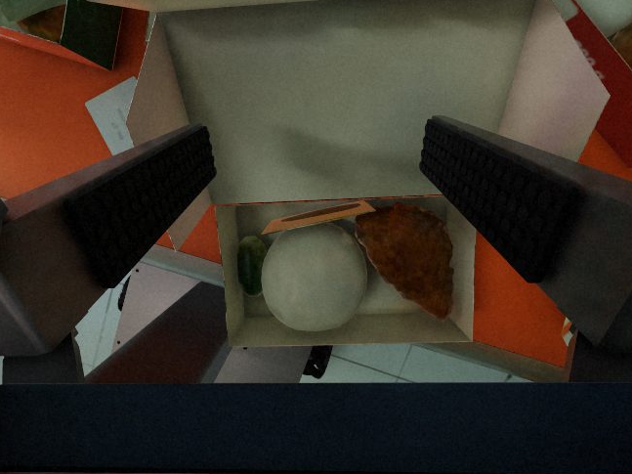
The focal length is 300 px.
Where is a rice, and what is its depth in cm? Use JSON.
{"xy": [305, 276], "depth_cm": 21.6}
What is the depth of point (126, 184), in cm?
6.6
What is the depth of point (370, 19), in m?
0.145
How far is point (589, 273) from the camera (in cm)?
4.8
